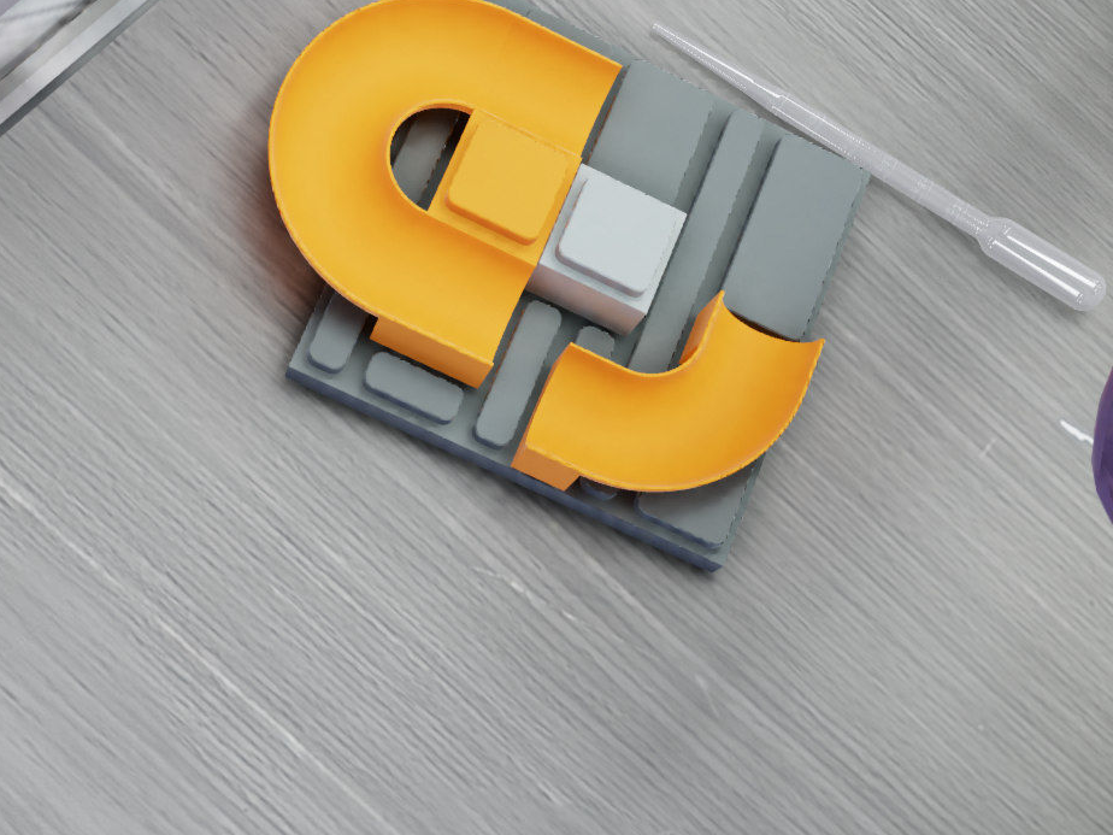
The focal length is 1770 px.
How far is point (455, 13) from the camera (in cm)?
47.9
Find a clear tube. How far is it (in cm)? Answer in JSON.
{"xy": [1081, 278], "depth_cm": 51.6}
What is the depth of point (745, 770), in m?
0.478
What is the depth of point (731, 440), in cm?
47.7
